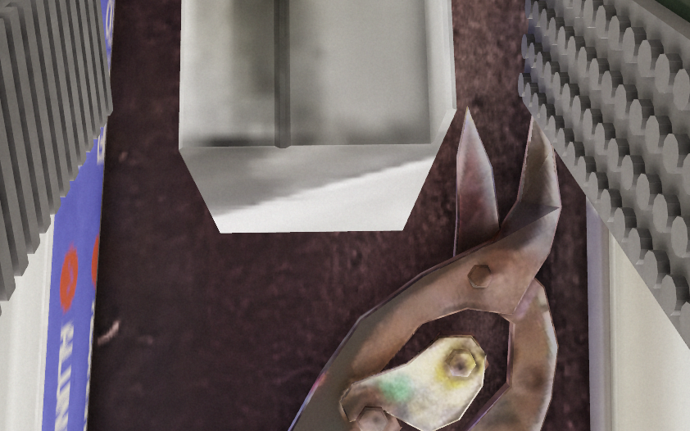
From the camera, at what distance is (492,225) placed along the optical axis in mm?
280

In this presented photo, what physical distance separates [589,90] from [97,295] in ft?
0.792

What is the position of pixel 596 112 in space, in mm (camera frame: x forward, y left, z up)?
(90, -25, 10)

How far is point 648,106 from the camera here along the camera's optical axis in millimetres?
77

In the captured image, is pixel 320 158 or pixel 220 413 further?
pixel 220 413

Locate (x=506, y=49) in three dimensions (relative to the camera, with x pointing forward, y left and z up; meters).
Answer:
(0.302, -0.053, 0.055)

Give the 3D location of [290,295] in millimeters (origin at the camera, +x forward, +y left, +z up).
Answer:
(308, 19, -27)

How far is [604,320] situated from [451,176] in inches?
2.66

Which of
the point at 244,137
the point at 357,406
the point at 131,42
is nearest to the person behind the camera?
the point at 244,137

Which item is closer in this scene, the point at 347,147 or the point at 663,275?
the point at 663,275

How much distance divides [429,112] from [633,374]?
0.213 meters

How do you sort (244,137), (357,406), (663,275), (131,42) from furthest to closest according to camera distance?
(131,42), (357,406), (244,137), (663,275)

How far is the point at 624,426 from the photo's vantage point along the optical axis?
0.958 ft

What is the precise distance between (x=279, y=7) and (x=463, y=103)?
7.89 inches

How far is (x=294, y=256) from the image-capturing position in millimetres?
307

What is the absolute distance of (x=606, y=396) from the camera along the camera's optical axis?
294 mm

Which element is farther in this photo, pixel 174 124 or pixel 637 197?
pixel 174 124

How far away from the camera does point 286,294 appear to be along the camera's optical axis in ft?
1.011

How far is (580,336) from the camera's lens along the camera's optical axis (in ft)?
1.030

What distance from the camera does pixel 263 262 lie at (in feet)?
1.006

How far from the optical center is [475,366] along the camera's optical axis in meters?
0.275

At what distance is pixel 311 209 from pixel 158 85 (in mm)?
178

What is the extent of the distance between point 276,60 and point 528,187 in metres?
0.185
